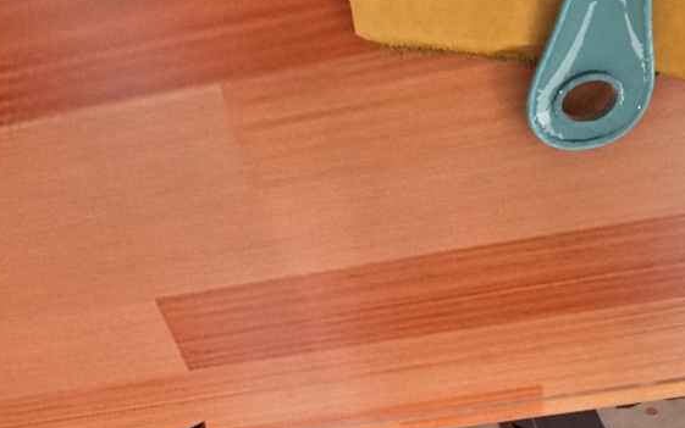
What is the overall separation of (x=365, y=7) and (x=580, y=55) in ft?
0.172

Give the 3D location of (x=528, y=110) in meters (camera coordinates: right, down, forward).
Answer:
(0.046, -0.026, 0.141)

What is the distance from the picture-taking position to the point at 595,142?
145mm

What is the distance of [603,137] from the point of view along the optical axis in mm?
145

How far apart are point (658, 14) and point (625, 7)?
0.43 inches

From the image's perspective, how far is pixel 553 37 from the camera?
0.130 m

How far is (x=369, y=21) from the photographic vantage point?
5.32 inches

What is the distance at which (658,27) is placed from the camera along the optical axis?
13.3cm

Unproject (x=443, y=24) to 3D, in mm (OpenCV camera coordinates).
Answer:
(24, -44, 134)

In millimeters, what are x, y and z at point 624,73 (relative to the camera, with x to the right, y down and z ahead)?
(68, -34, 137)

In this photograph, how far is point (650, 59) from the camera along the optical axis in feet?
0.435

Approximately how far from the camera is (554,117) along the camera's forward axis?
0.143 m

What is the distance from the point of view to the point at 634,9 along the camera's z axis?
0.127m

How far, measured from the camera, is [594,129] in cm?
14.5
